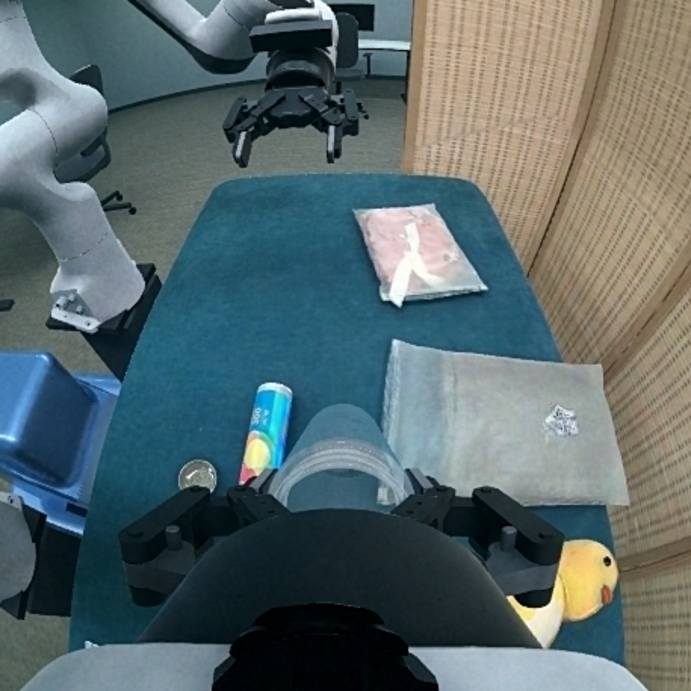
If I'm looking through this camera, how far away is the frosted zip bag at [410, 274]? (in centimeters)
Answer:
60.3
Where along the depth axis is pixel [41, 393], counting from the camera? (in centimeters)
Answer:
47.5
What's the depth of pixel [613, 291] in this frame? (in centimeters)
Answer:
74.0
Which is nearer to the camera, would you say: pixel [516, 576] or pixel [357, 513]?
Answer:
pixel [357, 513]
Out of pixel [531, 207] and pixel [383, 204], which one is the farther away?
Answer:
pixel [531, 207]
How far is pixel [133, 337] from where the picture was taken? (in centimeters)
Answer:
59.1
